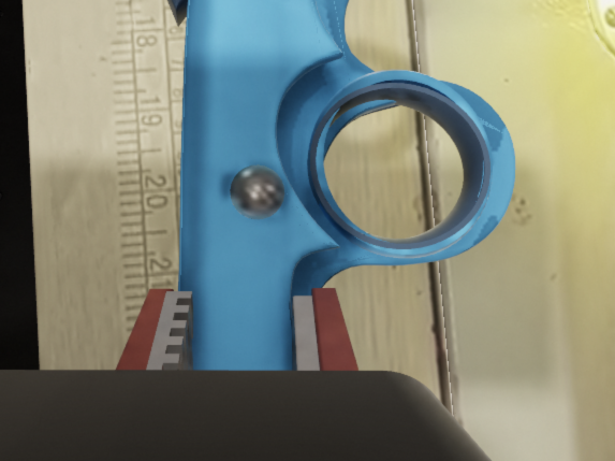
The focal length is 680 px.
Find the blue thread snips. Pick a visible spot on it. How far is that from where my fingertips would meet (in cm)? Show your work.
Where the fingertips would meet: at (243, 340), depth ≈ 11.0 cm
Blue thread snips: at (274, 107), depth ≈ 11.0 cm
Forward = object depth − fingertip depth = 11.0 − 11.0 = 0.0 cm
Right of the fingertips ≈ 0.5 cm
Down from the fingertips ≈ -3.8 cm
Straight-line distance = √(forward² + right² + down²) = √(0.0² + 0.5² + (-3.8)²) = 3.8 cm
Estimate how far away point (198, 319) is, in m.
0.11
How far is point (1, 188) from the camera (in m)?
0.67
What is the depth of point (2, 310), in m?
0.66
